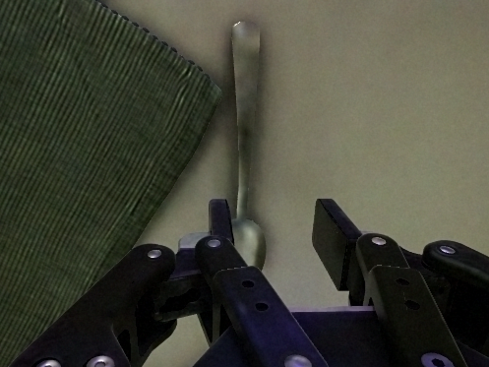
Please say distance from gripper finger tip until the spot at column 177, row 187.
86 mm
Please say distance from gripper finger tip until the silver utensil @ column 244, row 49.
95 mm
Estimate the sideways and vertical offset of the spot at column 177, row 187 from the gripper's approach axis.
left: 42 mm, then down: 12 mm
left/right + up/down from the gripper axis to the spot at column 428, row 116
right: 105 mm, then up: 29 mm
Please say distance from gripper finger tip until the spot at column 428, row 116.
133 mm
